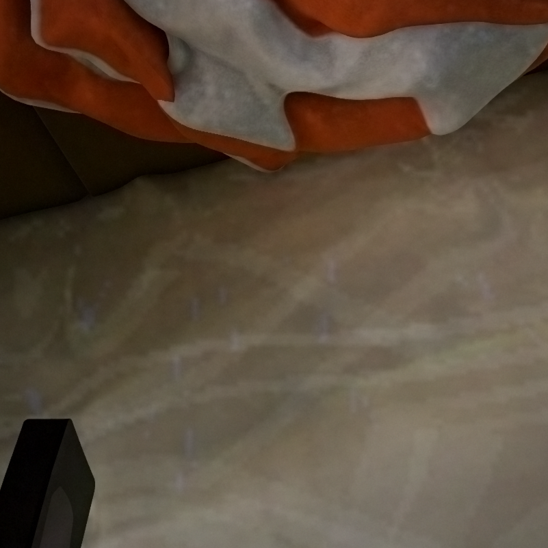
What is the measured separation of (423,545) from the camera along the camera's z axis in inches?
17.43

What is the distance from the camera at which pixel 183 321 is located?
53.8 centimetres

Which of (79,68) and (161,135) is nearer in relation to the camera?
(79,68)

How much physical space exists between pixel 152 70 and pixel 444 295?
10.40 inches

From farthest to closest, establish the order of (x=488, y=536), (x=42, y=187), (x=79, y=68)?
(x=42, y=187)
(x=79, y=68)
(x=488, y=536)

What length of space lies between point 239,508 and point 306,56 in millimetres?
316

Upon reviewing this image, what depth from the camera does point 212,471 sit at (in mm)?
481

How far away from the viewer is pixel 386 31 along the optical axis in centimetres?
36.7

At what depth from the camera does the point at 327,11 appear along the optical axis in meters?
0.36

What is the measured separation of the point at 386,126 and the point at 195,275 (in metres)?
0.21

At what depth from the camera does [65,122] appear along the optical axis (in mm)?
620

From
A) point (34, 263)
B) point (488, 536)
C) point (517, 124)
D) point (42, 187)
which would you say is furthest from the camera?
point (42, 187)

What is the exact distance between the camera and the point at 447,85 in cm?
39.3

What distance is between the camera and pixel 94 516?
1.610ft

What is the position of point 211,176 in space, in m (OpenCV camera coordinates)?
(-0.063, -0.098, 0.651)

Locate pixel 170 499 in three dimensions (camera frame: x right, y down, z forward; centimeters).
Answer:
(-7.9, 17.1, 48.2)

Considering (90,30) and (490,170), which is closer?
(90,30)

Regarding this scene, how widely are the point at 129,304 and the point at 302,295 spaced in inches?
6.13

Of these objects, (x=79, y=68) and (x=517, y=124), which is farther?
(x=517, y=124)

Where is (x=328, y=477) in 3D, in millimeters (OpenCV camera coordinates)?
(39, 148, 463)

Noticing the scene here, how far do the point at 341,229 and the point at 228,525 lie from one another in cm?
25.3

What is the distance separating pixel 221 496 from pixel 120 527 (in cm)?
8.3

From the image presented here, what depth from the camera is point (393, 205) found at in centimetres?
54.8
